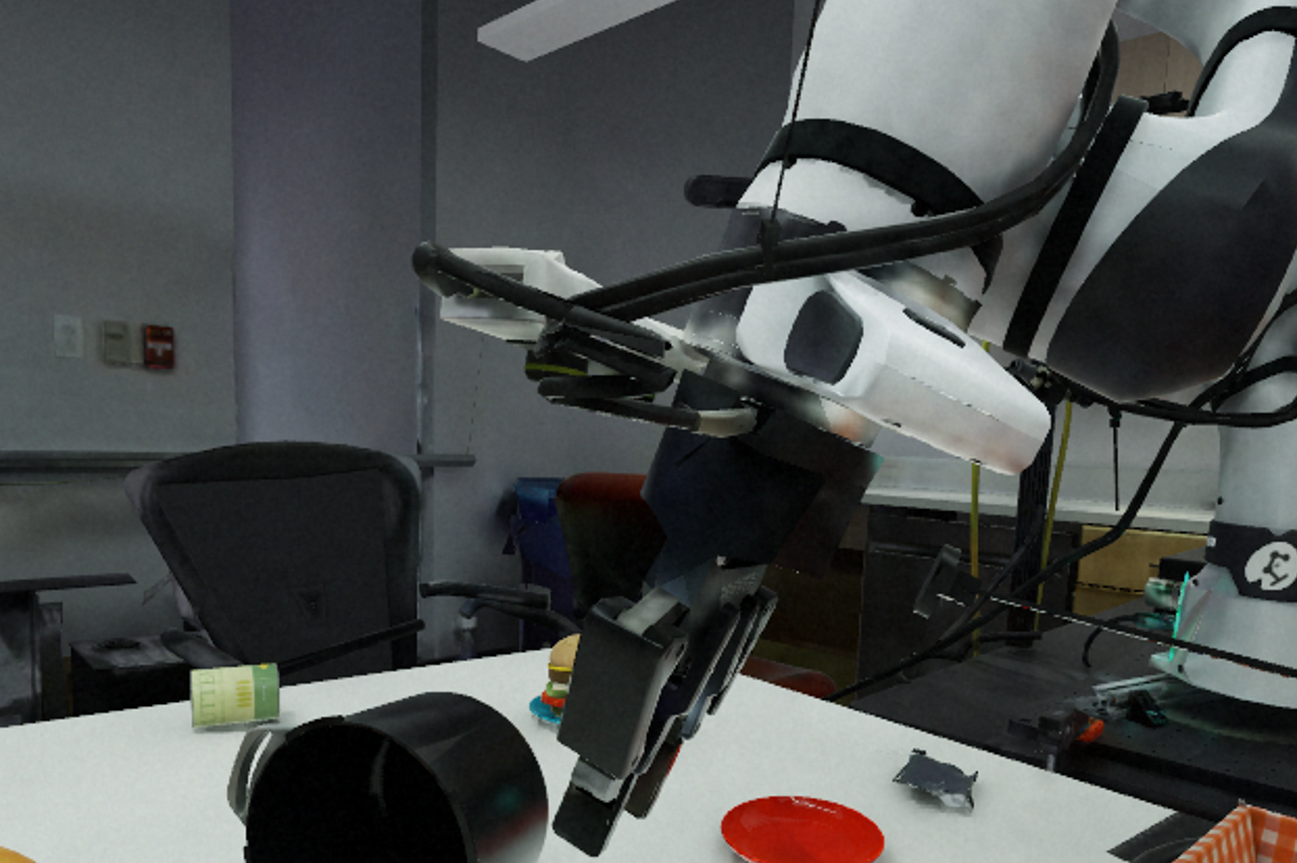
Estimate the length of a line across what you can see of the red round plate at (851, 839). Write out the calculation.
Real size ≈ 9.2 cm
Edges: (724, 836), (883, 836)
Apparent size = 883 - 724 = 159 px
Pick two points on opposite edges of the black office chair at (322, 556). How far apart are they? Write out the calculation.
Real size ≈ 40.7 cm
Edges: (175, 577), (418, 543)
Apparent size = √((418 - 175)² + (577 - 543)²) = 245 px
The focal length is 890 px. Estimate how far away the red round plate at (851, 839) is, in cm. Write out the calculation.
Depth = focal length × real size / apparent size = 890 × 9.2 / 159 = 51.5 cm
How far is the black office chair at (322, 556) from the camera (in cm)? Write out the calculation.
Depth = focal length × real size / apparent size = 890 × 40.7 / 245 = 147.8 cm
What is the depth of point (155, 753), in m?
0.623
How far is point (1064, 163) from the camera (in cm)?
26.3
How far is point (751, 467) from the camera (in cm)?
28.3
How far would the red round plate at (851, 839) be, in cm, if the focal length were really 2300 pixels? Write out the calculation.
Depth = focal length × real size / apparent size = 2300 × 9.2 / 159 = 133.1 cm
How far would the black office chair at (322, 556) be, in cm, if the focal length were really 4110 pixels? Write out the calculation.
Depth = focal length × real size / apparent size = 4110 × 40.7 / 245 = 682.8 cm
